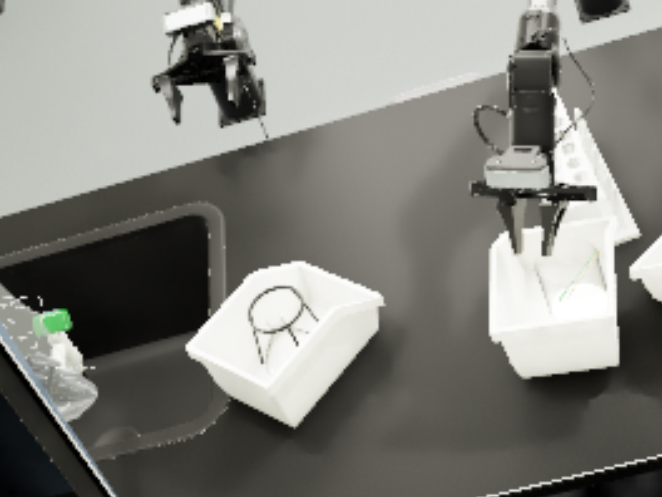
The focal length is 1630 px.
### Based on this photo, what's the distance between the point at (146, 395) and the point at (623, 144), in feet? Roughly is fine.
The distance is about 3 feet.

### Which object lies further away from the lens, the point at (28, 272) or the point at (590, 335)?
The more distant is the point at (28, 272).

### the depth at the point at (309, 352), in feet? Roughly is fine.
The point at (309, 352) sits about 7 feet away.

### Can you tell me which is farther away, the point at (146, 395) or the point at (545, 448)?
It's the point at (146, 395).

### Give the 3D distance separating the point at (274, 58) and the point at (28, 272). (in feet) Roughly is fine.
Approximately 5 feet.

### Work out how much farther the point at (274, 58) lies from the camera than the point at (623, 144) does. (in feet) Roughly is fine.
5 feet farther.

